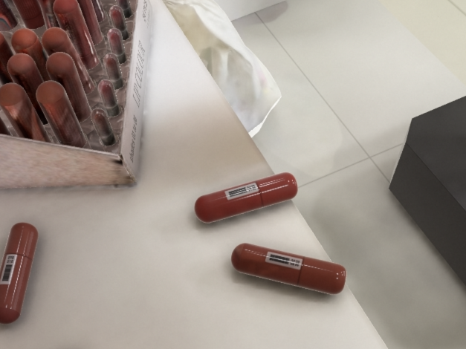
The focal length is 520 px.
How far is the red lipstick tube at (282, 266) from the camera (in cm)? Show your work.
Actual span ≈ 7.8 cm
Endpoints: (232, 254), (345, 281)
Span in pixels = sqrt((345 - 232)^2 + (281 - 254)^2) = 116 px
Depth = focal length * actual span / span in pixels = 520 * 7.8 / 116 = 35.0 cm
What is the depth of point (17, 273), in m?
0.38
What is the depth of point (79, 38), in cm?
44.7
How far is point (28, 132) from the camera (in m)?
0.41
